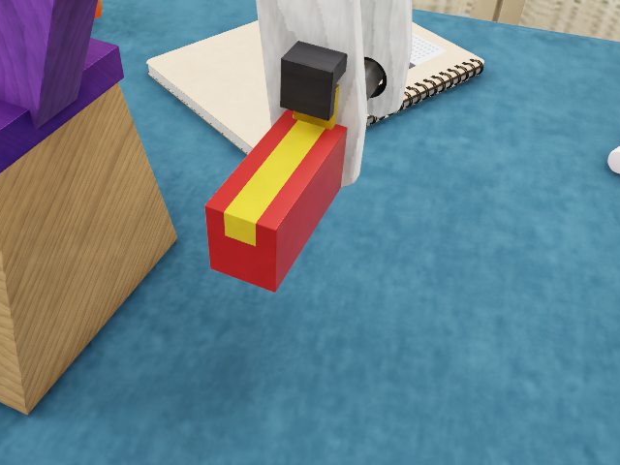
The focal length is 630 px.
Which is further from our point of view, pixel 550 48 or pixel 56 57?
pixel 550 48

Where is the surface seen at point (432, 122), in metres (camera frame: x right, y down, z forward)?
(0.085, -0.077, 0.435)

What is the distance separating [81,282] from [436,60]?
322 mm

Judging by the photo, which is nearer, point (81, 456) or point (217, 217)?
point (217, 217)

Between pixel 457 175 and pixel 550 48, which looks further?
pixel 550 48

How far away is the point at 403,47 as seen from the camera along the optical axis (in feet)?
0.555

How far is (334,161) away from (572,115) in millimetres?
363

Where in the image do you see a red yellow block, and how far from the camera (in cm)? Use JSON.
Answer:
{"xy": [297, 185], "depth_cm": 13.1}

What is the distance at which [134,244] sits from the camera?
0.980 feet

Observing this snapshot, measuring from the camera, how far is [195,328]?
0.300 metres

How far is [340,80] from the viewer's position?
140 mm

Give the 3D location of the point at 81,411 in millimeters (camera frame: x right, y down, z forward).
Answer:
(-97, 76, 267)

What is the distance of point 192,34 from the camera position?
505mm

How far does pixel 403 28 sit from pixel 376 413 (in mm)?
171

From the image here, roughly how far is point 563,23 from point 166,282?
2.562 ft

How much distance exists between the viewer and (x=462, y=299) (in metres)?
0.321

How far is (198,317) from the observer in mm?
305

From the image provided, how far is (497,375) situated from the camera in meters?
0.290
